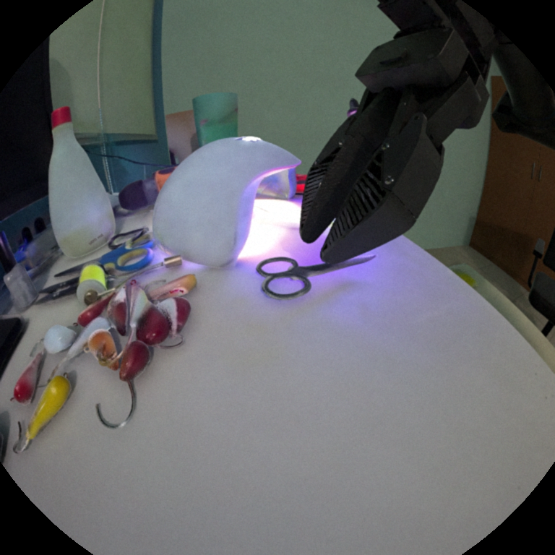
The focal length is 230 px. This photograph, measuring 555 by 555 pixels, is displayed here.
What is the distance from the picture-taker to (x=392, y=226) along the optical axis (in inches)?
3.92

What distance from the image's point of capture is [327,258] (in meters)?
0.126

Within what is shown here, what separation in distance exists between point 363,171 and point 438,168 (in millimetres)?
41

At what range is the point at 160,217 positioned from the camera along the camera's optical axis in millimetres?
182

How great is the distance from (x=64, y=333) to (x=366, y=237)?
177 mm

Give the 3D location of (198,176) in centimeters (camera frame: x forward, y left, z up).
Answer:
(16.9, 6.5, 8.3)

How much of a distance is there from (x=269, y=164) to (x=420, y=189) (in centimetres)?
12.3

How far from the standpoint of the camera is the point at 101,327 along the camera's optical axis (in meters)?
0.102

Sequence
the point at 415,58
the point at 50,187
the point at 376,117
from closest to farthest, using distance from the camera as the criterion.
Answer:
the point at 415,58
the point at 376,117
the point at 50,187

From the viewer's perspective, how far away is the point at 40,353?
0.268ft

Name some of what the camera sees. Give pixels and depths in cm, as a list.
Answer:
- work chair (536, 299): 56.2 cm
- small scissors (317, 269): 15.2 cm
- white lamp (233, 171): 16.3 cm
- white bottle (82, 221): 18.3 cm

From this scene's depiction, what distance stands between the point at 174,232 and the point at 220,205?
49 millimetres

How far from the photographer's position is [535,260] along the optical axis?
671 millimetres

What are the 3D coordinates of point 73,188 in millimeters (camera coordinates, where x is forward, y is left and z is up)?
(163, 219, 96)

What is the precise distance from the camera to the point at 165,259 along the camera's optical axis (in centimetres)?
16.3

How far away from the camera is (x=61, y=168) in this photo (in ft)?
0.485

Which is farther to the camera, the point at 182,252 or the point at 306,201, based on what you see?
the point at 182,252

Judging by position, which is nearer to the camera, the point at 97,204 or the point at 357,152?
the point at 357,152
